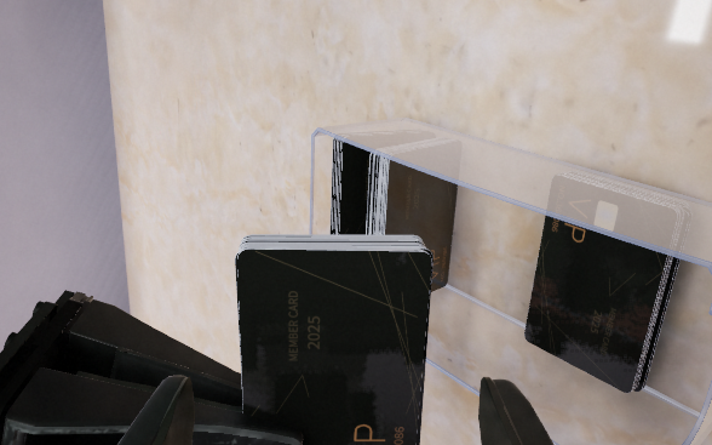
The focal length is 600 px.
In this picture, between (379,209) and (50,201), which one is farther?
(50,201)

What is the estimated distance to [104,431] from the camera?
0.16 m

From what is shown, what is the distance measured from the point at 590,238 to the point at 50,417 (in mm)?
211

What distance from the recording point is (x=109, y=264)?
84.5 centimetres

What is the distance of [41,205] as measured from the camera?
29.71 inches

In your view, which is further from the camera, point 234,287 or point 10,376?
point 234,287

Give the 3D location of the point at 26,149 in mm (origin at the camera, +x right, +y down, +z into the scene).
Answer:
(-397, -87, 720)

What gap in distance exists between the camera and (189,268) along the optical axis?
62.5 centimetres

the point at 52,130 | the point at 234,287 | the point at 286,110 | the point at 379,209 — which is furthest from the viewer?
the point at 52,130

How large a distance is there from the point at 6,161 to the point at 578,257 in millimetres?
685

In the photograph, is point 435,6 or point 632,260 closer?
point 632,260

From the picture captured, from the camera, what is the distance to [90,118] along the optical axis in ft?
2.49

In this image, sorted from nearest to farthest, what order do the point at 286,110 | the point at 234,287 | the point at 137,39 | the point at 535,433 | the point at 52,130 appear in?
the point at 535,433 < the point at 286,110 < the point at 234,287 < the point at 137,39 < the point at 52,130

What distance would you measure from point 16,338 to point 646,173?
0.24 m

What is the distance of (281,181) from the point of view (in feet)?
1.50

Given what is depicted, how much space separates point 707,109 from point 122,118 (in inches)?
23.69

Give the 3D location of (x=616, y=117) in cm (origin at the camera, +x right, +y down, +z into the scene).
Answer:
(11.0, -4.4, 25.3)

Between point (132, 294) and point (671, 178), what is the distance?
0.69 metres

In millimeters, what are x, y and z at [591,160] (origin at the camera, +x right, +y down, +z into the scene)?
(104, -27, 266)

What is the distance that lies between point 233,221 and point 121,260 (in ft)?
1.31

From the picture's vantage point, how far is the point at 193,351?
0.666 ft

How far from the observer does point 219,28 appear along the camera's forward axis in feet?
1.56

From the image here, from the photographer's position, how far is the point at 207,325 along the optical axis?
621 millimetres
